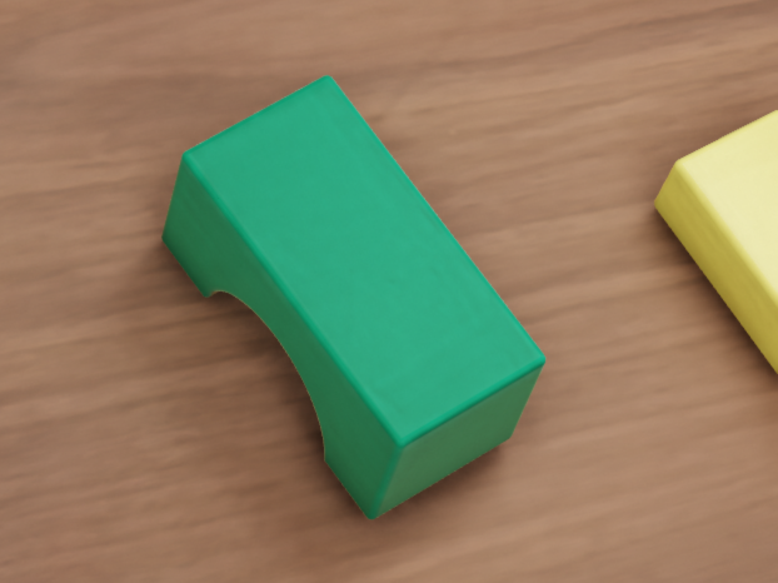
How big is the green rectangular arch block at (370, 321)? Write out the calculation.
Real span ≈ 6.5 cm
Endpoints: (227, 127), (473, 460)
Span in the image = √((473 - 227)² + (460 - 127)²) = 414 px
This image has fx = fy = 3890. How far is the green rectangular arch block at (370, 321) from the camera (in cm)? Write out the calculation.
Distance = focal length · real span / span in the image = 3890 · 6.5 / 414 = 61.1 cm
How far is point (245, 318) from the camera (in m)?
0.633
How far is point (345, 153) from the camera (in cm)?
61.5
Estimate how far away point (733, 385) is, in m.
0.645
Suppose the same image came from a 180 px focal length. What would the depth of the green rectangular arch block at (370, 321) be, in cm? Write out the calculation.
Distance = focal length · real span / span in the image = 180 · 6.5 / 414 = 2.8 cm
